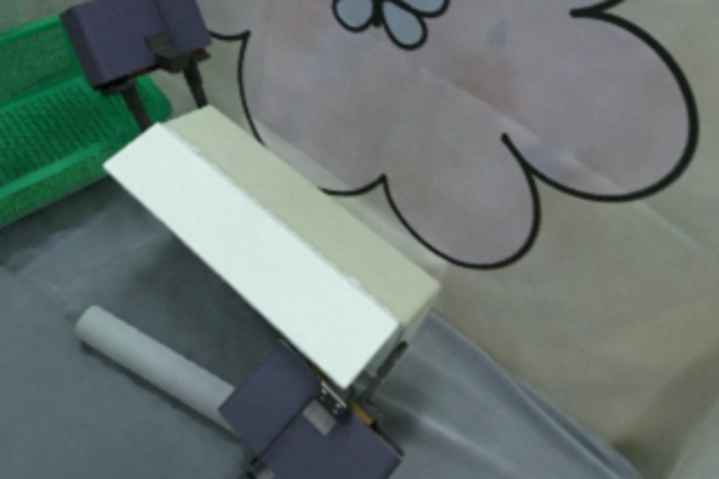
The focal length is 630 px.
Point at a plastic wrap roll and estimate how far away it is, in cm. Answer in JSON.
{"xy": [180, 378], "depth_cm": 69.2}
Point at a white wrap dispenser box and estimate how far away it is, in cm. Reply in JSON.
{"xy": [338, 320], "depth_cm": 56.4}
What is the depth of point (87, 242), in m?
0.824
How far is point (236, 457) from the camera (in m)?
0.685
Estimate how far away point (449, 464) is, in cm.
71.0
